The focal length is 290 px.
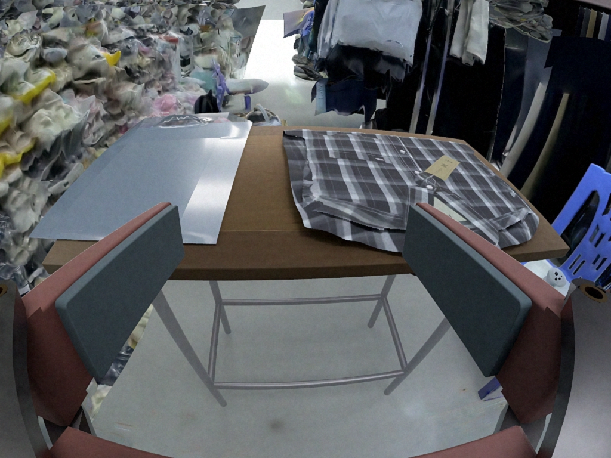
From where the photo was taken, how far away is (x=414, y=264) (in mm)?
89

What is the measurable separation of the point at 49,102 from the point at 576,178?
272.9 cm

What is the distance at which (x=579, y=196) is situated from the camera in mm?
719

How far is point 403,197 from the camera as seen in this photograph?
38.9 centimetres

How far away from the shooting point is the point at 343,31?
33.61 inches

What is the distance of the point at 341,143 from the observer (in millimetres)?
507

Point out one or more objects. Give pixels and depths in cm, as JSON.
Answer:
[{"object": "grey plastic bag", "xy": [144, 155], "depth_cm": 47.6}, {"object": "blue plastic chair", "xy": [599, 176], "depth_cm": 63.8}]

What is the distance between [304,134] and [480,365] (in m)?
0.529

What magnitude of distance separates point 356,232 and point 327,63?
1046mm

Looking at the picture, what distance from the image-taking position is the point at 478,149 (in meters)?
1.262

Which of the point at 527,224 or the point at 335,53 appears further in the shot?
the point at 335,53

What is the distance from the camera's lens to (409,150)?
52.4cm

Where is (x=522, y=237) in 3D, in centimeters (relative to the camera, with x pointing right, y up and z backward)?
(32.4, -1.2, -34.7)

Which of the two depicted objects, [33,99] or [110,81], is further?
[110,81]

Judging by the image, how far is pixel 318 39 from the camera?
98.5cm

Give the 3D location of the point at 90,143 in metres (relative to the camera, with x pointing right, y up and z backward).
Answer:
(-1.188, 0.474, -1.245)

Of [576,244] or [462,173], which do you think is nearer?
[462,173]

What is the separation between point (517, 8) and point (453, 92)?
2.173 feet
